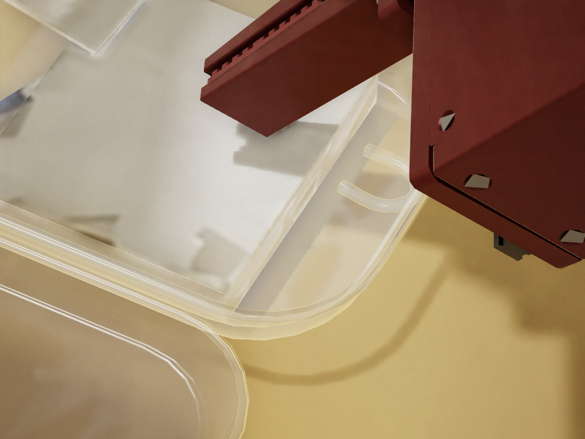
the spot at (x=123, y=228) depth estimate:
465 mm.
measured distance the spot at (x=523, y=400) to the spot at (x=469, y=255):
44 mm.
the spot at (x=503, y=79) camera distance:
344 mm.
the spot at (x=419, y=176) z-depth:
354 mm.
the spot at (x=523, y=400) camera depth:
458 mm.
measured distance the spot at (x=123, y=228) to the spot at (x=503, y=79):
148 mm.
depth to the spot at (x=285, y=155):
477 mm.
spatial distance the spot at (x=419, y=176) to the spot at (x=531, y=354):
124 mm.
